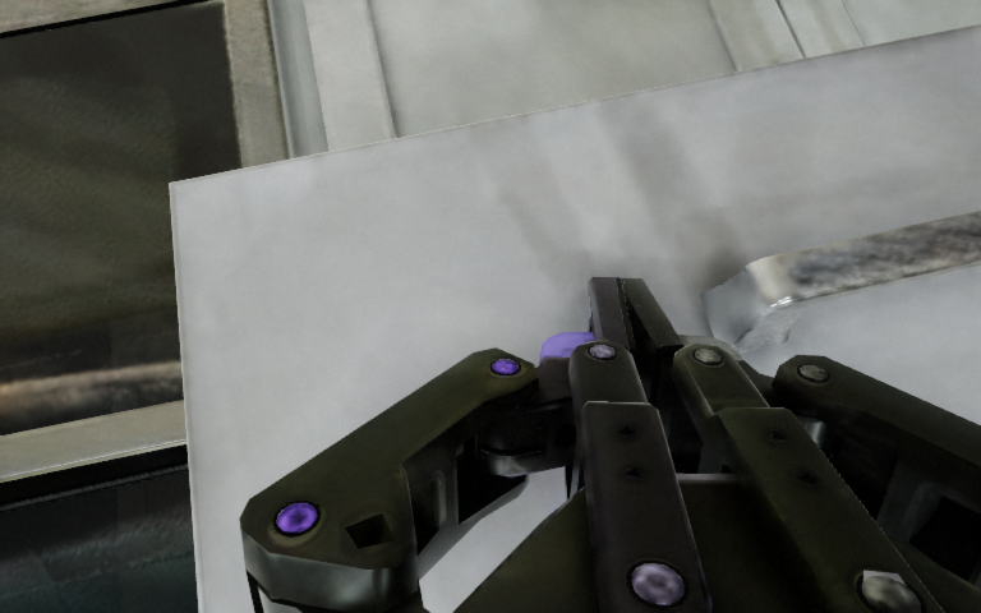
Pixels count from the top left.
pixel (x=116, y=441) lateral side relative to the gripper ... left
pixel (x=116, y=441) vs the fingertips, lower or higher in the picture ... lower
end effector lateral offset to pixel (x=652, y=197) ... 0.015 m right
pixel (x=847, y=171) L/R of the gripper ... right
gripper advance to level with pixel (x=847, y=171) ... 0.040 m
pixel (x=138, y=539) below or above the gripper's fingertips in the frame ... below
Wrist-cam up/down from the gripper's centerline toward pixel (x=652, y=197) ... up
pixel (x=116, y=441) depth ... 0.444 m
